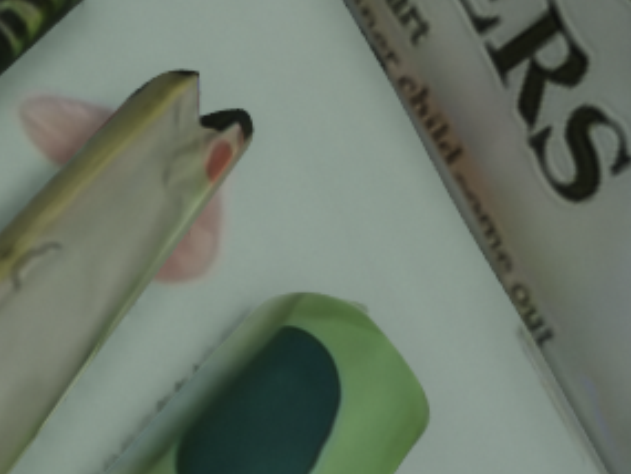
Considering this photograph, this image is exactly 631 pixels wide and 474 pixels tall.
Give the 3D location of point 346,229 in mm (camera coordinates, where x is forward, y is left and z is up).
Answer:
(543, -12, 3)

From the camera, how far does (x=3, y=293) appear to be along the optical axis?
36.2cm

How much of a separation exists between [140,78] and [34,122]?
0.056 m

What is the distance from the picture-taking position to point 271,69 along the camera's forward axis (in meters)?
0.554

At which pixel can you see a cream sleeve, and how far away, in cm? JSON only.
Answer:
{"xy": [125, 204], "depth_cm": 40.5}

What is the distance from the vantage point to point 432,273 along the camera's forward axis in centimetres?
56.7

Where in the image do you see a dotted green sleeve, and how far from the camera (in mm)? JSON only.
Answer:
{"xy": [266, 435], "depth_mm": 413}

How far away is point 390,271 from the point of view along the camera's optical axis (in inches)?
21.64

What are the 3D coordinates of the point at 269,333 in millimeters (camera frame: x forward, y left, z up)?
(452, 15, -31)

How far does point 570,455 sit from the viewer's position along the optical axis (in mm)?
576

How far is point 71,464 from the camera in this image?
414 millimetres

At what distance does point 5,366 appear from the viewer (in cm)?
35.3

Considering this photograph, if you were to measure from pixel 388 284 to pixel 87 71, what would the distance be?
0.148 metres

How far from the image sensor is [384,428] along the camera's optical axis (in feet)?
1.453

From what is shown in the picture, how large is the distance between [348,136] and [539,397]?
13.3 cm
